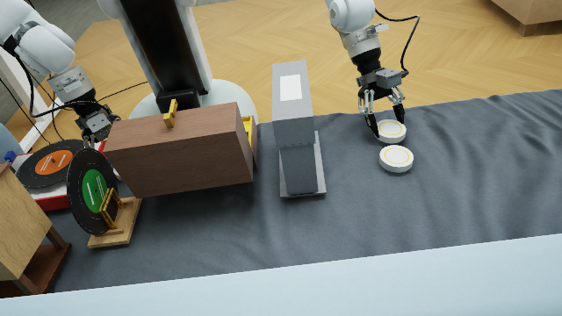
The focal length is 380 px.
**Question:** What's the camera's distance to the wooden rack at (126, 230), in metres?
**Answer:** 0.781

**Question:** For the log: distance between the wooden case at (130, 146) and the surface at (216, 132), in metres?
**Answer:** 0.163

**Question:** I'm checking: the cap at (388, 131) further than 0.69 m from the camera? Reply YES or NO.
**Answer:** YES.

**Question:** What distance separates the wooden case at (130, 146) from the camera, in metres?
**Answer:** 0.694

